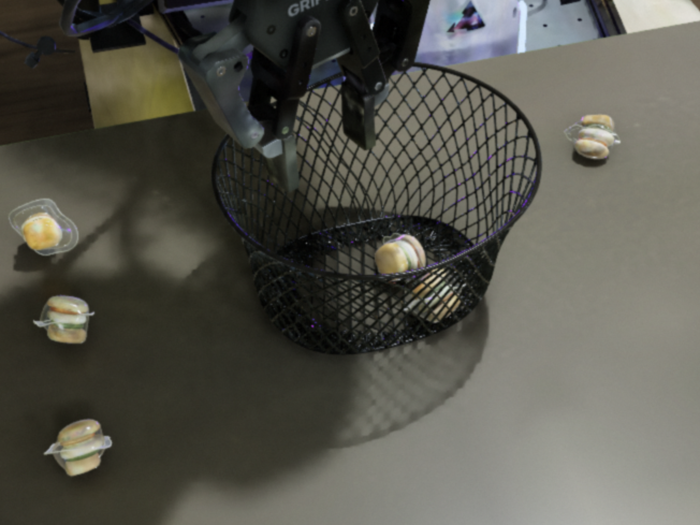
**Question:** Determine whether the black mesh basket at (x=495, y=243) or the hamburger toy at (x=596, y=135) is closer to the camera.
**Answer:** black mesh basket

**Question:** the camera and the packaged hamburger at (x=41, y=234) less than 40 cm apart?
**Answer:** no

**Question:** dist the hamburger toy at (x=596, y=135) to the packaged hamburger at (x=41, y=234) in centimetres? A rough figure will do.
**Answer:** 39

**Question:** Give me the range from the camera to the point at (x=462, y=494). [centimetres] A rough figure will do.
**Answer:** 63

